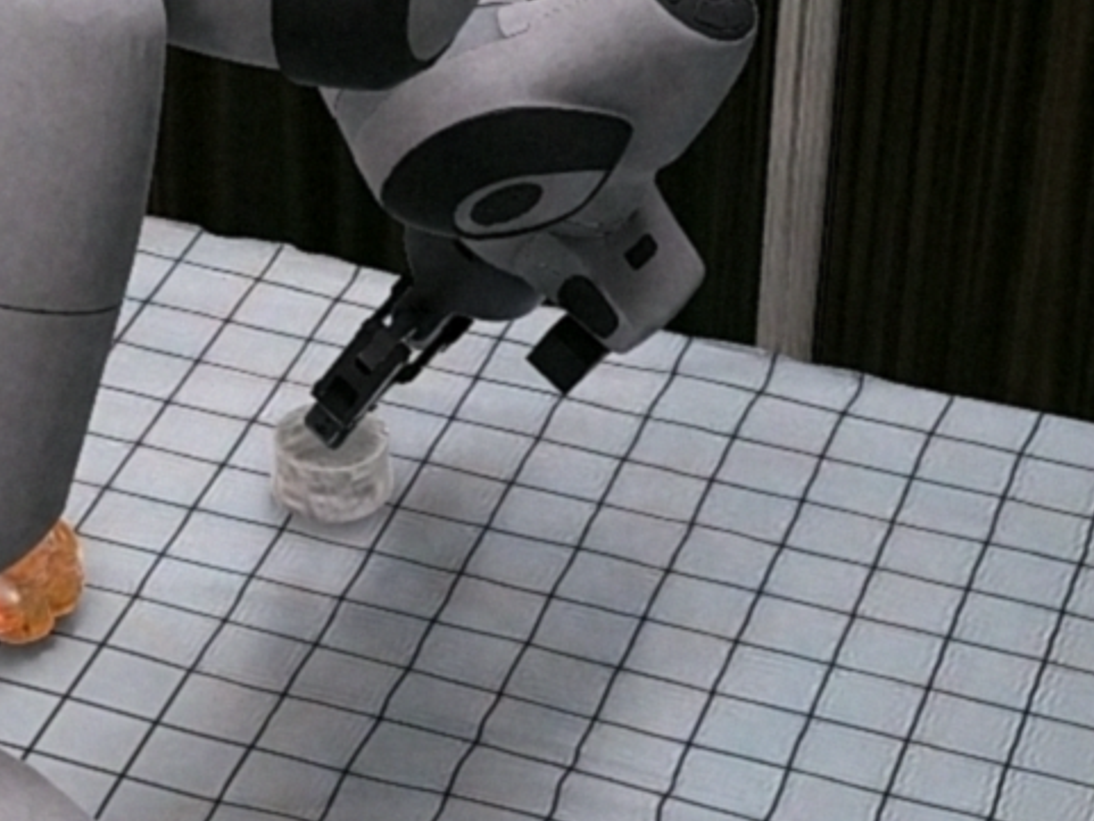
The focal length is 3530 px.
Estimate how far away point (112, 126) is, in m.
1.01
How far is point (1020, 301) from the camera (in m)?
2.27
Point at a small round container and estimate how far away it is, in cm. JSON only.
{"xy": [340, 494], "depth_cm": 175.1}
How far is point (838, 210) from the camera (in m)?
2.52
